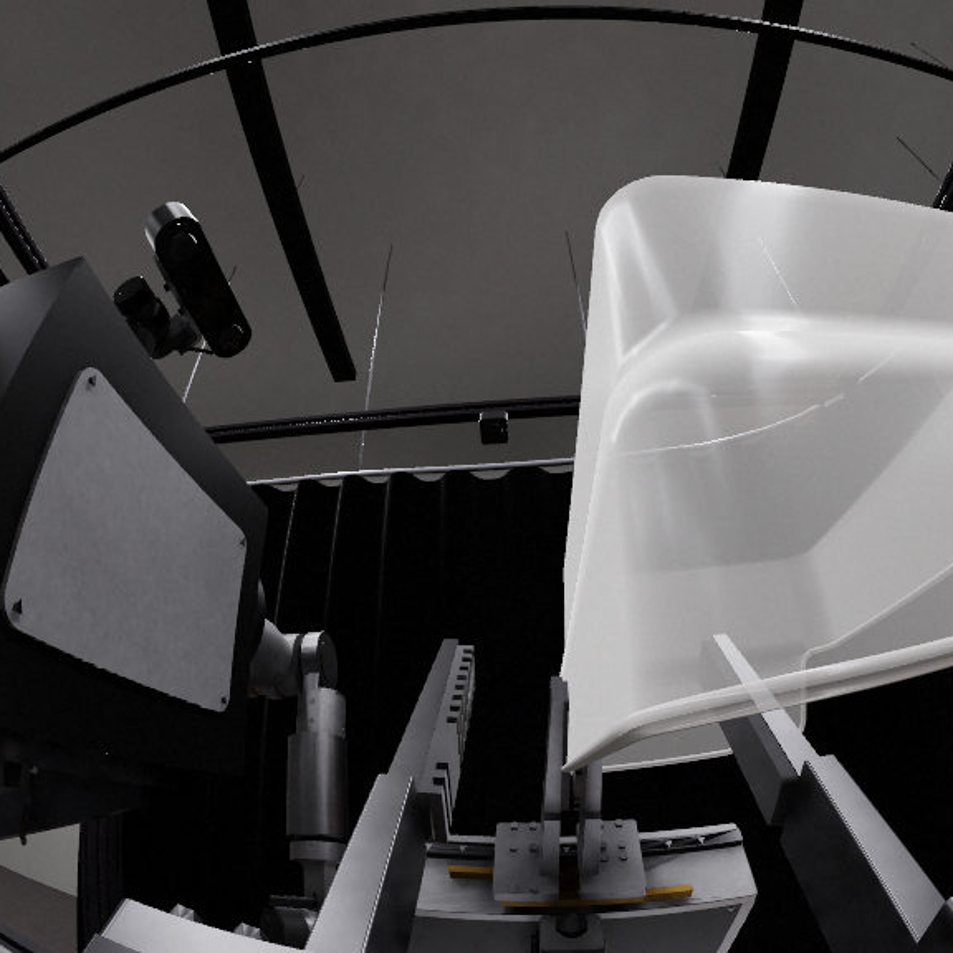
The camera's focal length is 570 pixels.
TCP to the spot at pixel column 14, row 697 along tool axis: 17 mm.
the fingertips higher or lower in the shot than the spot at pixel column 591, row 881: Higher.
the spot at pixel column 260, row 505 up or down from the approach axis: Down.
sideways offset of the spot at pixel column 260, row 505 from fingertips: Left: 247 mm.
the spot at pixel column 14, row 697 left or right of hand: Left.
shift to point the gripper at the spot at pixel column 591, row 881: Right: 9 mm, down: 122 mm.
